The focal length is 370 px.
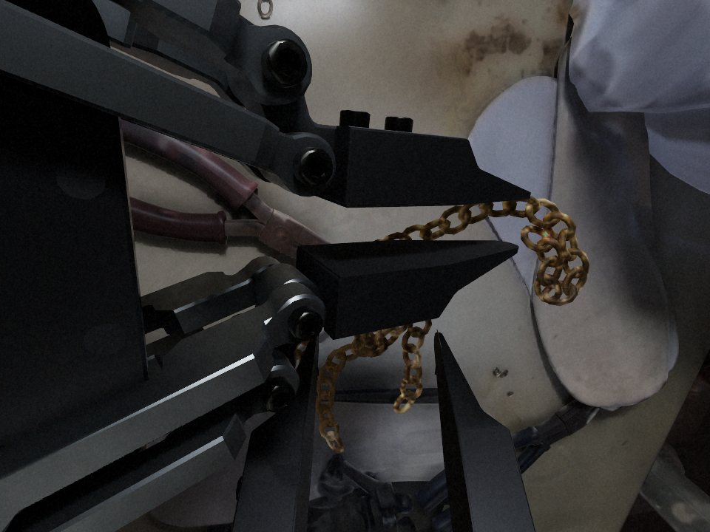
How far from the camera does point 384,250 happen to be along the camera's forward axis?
8.4cm

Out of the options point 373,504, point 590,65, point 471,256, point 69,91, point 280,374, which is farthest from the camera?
point 373,504

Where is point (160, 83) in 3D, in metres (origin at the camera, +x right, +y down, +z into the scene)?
(-0.019, -0.018, 0.037)

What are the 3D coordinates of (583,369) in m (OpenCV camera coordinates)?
(0.162, 0.073, 0.258)

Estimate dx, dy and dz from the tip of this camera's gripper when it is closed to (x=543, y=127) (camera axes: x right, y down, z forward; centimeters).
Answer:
(9.9, -9.9, 8.5)

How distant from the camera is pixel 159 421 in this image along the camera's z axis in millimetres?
48

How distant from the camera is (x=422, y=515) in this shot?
295mm

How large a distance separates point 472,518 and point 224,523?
9.51 inches

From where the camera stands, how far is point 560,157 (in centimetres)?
20.9

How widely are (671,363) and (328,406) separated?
0.880ft

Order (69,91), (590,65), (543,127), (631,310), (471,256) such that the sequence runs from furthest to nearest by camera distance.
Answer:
1. (631,310)
2. (543,127)
3. (590,65)
4. (471,256)
5. (69,91)

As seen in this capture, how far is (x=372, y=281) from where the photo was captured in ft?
0.225

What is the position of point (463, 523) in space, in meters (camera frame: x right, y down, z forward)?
(0.024, 0.056, 0.080)

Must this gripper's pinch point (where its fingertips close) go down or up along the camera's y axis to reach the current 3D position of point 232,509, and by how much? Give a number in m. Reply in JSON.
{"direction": "down", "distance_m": 0.140}

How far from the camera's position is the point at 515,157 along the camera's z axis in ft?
0.676

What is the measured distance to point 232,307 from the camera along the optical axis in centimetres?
7.3

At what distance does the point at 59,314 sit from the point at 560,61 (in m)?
0.234

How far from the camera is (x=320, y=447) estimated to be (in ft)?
0.814

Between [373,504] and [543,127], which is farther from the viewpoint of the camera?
[373,504]

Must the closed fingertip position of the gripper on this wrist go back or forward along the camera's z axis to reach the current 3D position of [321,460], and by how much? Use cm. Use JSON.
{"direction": "forward", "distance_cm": 13.3}

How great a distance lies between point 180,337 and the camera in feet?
0.261

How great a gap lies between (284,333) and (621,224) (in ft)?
0.836

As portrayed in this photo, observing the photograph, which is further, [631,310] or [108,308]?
[631,310]

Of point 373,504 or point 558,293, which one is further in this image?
point 373,504

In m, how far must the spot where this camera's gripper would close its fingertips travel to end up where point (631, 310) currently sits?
0.224

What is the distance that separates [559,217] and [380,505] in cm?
20.4

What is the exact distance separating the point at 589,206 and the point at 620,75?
9.0 cm
